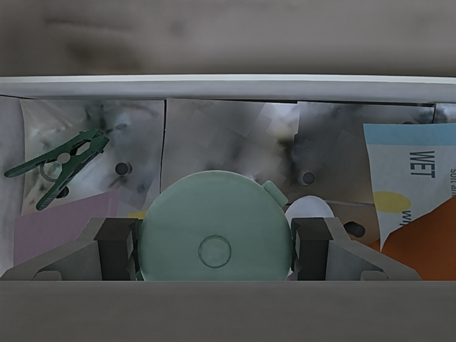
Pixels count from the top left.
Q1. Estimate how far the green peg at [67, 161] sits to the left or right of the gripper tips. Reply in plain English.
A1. Should be 7.8 cm to the left.

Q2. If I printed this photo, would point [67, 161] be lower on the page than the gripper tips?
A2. No.

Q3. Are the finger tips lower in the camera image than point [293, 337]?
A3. No.

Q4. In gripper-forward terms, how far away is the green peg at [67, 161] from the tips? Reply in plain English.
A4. 8.0 cm.

